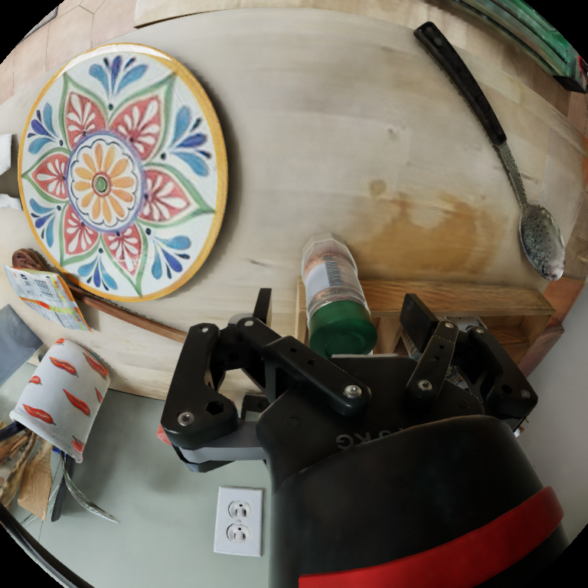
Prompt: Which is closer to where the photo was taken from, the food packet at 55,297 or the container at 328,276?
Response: The container.

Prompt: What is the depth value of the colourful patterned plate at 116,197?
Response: Roughly 7.5 inches.

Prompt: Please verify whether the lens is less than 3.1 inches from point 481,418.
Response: Yes.

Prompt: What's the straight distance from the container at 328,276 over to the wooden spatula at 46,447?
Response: Roughly 19.3 inches.

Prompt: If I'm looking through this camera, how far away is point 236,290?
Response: Roughly 10.3 inches.

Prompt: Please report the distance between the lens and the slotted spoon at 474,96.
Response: Roughly 5.1 inches.

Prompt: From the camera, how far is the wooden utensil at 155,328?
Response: Roughly 11.1 inches.

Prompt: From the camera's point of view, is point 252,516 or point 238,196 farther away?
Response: Point 252,516.

